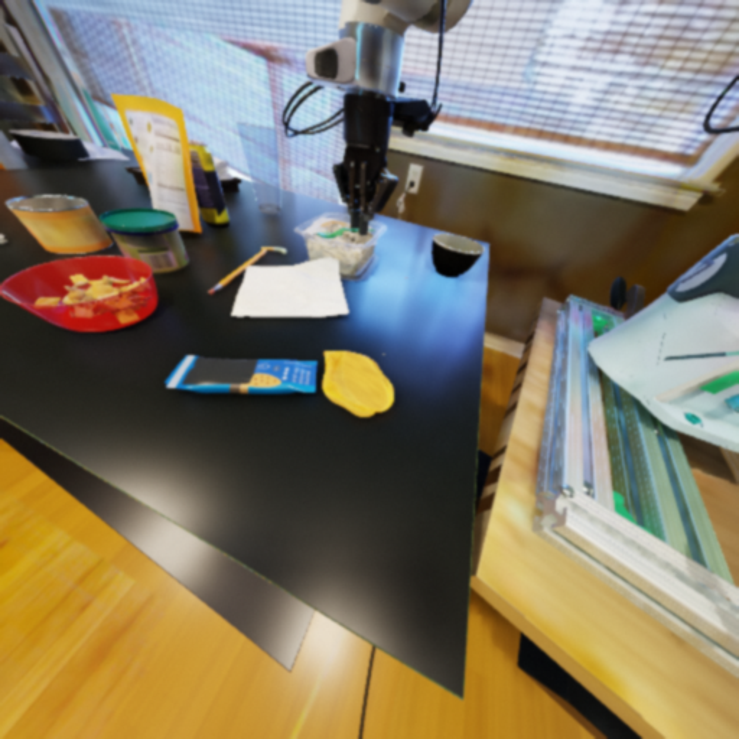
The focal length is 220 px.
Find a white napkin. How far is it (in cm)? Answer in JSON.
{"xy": [311, 285], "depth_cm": 39.5}
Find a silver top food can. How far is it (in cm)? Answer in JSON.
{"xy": [85, 238], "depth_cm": 36.0}
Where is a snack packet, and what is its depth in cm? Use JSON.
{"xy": [303, 377], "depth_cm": 23.9}
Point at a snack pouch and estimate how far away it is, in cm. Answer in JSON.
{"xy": [169, 145], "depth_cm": 38.0}
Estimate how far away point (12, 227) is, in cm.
39.7
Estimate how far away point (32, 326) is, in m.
0.250
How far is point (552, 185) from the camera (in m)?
1.013
